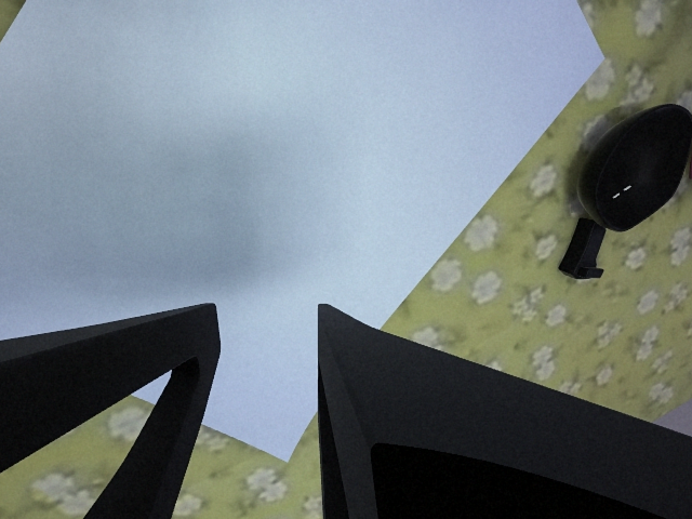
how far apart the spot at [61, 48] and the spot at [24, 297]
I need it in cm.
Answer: They're about 10.1 cm apart.
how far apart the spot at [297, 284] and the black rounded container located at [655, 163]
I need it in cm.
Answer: They're about 24.0 cm apart.
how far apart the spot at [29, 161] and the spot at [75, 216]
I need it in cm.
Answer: They're about 2.4 cm apart.
